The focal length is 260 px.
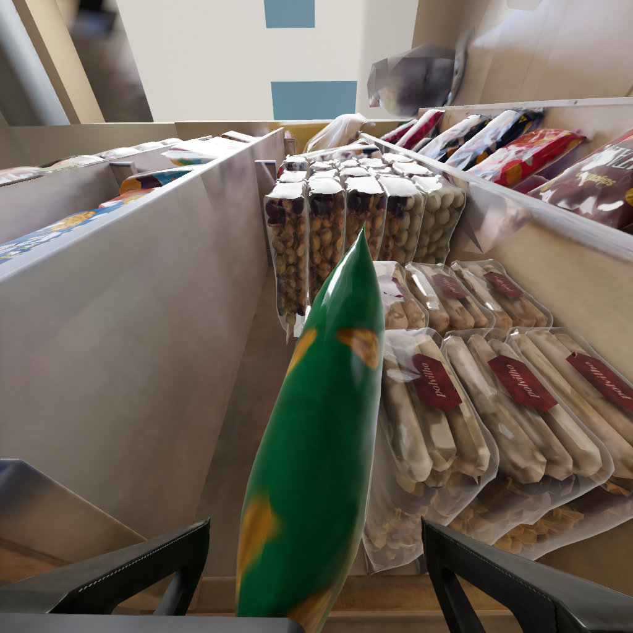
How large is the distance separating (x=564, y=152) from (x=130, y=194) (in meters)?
0.856

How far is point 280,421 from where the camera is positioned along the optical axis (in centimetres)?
11.3

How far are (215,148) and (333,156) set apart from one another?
30.4cm

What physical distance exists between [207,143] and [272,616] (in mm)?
864

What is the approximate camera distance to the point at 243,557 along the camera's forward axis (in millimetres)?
86

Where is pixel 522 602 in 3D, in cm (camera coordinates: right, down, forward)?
(4.7, 6.6, 6.0)

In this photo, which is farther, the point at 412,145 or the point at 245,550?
the point at 412,145

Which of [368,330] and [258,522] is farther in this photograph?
[368,330]

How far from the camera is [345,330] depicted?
0.139 meters

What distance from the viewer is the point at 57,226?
0.299 meters

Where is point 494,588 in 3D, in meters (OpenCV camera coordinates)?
(0.047, 0.072, 0.069)

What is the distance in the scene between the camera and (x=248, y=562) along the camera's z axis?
81 mm

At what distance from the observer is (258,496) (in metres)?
0.096

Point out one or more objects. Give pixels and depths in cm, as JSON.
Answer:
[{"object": "green snack bag", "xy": [297, 459], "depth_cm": 9.8}, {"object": "red snack bag", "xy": [516, 168], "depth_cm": 55.3}, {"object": "clear food pack", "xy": [288, 230], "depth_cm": 34.9}]

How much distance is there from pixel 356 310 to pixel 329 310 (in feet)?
0.050

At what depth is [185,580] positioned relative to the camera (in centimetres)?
9.5

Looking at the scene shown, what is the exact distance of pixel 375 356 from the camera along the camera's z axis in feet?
0.480
